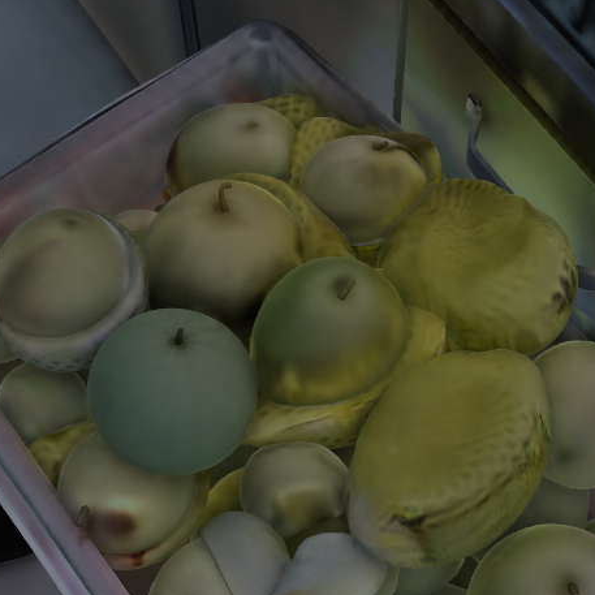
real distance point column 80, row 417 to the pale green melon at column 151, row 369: 109mm
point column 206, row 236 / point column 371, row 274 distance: 108mm
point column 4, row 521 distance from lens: 1533mm
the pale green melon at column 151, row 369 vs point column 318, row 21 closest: the pale green melon at column 151, row 369
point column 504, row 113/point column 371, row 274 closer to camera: point column 371, row 274
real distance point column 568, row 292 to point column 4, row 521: 929mm
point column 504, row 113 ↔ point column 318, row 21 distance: 273mm
